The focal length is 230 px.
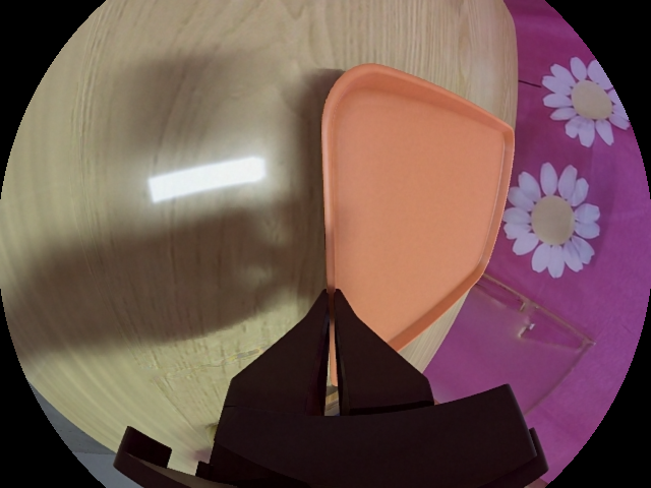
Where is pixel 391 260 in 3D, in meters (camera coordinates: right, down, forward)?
(0.045, 0.011, 0.149)

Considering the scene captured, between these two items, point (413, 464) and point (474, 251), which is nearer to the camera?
point (413, 464)

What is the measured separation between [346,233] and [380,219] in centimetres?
2.5

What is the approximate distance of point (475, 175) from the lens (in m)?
0.183

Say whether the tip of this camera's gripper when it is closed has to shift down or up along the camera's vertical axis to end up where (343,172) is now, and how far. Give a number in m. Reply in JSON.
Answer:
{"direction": "up", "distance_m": 0.061}

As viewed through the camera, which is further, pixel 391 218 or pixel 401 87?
pixel 391 218

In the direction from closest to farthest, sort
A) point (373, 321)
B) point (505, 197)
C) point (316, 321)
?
1. point (316, 321)
2. point (373, 321)
3. point (505, 197)

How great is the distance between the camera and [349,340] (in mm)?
63

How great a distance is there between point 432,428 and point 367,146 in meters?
0.110

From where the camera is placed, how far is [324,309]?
0.285ft

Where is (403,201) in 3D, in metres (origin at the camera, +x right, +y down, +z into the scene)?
(0.048, -0.026, 0.132)

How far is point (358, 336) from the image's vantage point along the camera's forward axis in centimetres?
6.5

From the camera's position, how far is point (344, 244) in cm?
11.9

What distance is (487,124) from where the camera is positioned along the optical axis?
16.1cm

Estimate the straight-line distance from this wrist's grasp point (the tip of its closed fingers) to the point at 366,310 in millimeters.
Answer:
52

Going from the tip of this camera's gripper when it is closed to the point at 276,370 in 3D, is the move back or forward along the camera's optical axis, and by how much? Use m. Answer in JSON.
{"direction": "back", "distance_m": 0.069}

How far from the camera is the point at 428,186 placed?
0.142 metres

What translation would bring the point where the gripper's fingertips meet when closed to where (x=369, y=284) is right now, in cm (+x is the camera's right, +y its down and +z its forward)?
(2.6, -0.2, 2.8)

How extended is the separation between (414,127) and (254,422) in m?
0.148

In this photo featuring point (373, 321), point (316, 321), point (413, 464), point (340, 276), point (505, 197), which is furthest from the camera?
point (505, 197)

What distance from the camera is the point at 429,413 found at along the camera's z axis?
34 mm

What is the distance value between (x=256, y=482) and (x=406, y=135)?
0.582 ft

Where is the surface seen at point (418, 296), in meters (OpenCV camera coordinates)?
(0.090, 0.050, 0.201)

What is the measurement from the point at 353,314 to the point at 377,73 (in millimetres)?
97

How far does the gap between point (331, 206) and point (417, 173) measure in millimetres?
77

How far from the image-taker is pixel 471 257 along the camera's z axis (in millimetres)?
262
